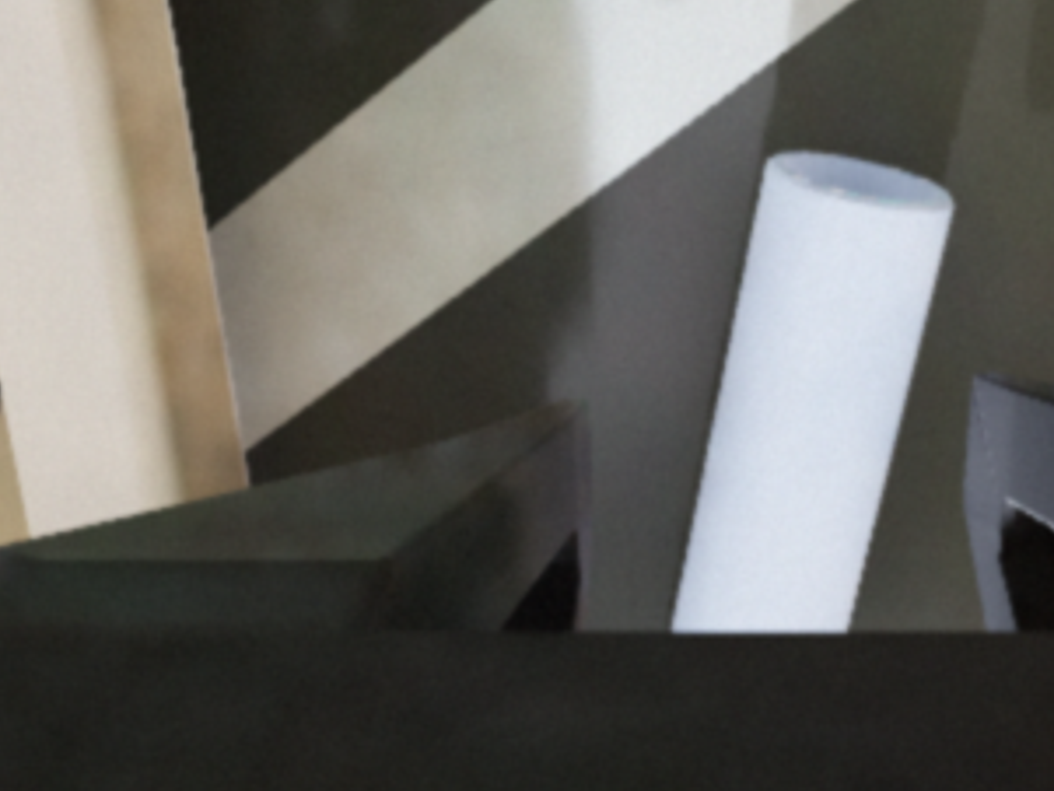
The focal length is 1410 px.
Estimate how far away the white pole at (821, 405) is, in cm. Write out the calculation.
Actual span: about 1.8 cm
Edges: (721, 384), (899, 422)
Apparent span = sqrt((899 - 721)^2 + (422 - 384)^2) = 182 px
Distance = focal length * actual span / apparent span = 1410 * 1.8 / 182 = 13.9 cm
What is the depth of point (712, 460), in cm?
14.4
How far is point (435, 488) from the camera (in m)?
0.079
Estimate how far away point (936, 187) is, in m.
0.142
